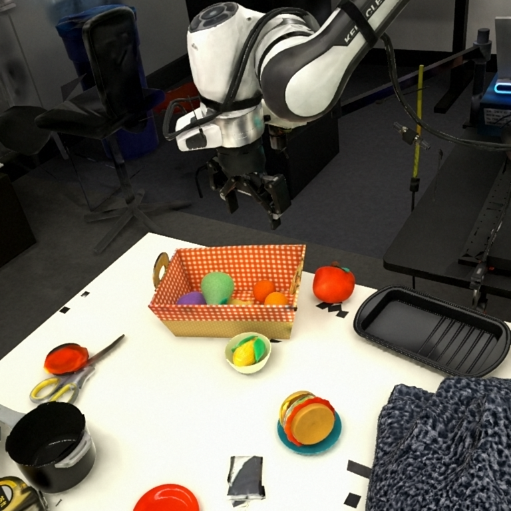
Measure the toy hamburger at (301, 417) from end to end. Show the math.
Real span ~ 8.1 cm
Edge pixels: (280, 407), (330, 431)
Span in pixels = sqrt((330 - 280)**2 + (431 - 407)**2) = 55 px
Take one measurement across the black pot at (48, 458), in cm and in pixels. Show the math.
Real span ~ 13.4 cm
Edge pixels: (45, 402), (51, 493)
Span in pixels = sqrt((51 - 45)**2 + (493 - 402)**2) = 91 px
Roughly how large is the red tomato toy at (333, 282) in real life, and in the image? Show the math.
Real span ~ 7.9 cm
Edge pixels: (314, 276), (353, 289)
Span in pixels = sqrt((353 - 314)**2 + (289 - 276)**2) = 41 px
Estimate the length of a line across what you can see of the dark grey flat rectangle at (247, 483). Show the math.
Real span ~ 4.9 cm
Edge pixels: (228, 483), (261, 483)
Span in pixels = 261 - 228 = 33 px
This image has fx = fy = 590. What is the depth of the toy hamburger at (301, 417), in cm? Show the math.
Depth = focal length * real span / span in pixels = 590 * 8.1 / 55 = 86.9 cm
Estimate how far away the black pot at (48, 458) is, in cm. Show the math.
Depth = focal length * real span / span in pixels = 590 * 13.4 / 91 = 86.9 cm
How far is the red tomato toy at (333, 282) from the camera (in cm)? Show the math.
Depth = focal length * real span / span in pixels = 590 * 7.9 / 41 = 113.7 cm
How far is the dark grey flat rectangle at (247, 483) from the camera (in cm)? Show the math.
Depth = focal length * real span / span in pixels = 590 * 4.9 / 33 = 87.6 cm
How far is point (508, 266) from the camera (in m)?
1.058
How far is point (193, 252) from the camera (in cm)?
117.6
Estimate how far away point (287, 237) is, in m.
2.711
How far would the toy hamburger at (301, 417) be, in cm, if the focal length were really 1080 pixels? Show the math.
Depth = focal length * real span / span in pixels = 1080 * 8.1 / 55 = 159.1 cm
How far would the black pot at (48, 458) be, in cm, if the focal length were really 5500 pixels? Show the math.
Depth = focal length * real span / span in pixels = 5500 * 13.4 / 91 = 809.9 cm
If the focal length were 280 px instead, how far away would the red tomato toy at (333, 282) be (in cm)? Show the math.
Depth = focal length * real span / span in pixels = 280 * 7.9 / 41 = 54.0 cm
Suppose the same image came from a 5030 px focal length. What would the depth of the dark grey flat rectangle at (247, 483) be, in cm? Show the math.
Depth = focal length * real span / span in pixels = 5030 * 4.9 / 33 = 746.9 cm
